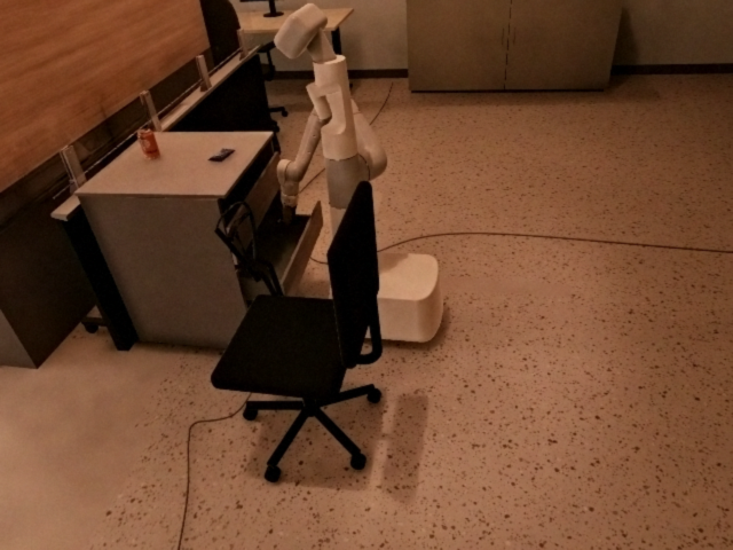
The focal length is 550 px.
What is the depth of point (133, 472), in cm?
209.7
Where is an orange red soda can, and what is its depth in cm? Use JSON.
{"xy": [152, 150], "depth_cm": 232.0}
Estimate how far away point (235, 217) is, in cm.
216.1
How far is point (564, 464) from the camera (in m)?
1.99
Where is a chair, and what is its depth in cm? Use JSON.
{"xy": [301, 338], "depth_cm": 191.0}
